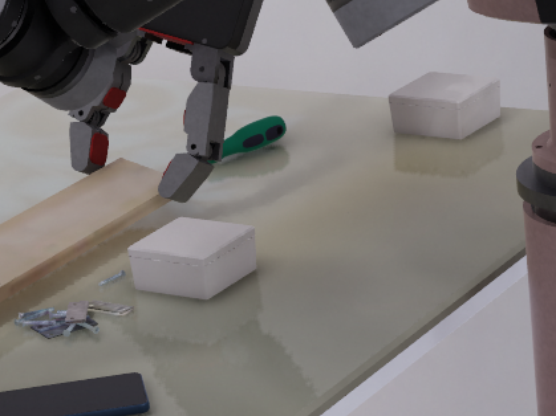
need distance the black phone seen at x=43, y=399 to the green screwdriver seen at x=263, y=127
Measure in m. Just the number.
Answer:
0.67
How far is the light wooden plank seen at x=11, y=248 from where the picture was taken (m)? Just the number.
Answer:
2.58
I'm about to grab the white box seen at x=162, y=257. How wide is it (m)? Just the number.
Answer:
0.12
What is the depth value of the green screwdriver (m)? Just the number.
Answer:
2.91
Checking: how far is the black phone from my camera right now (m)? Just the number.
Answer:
2.31
